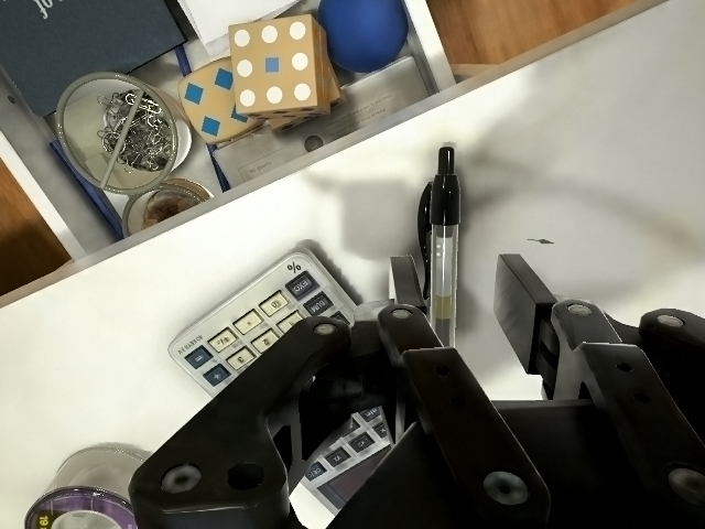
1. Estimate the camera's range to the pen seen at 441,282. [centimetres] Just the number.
19.1
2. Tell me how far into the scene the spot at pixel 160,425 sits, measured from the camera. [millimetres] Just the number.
232
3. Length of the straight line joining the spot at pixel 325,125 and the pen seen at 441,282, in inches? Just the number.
9.2
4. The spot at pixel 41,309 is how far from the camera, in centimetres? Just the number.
21.0
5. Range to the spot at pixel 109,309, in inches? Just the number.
8.3
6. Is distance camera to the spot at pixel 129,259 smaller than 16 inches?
Yes.
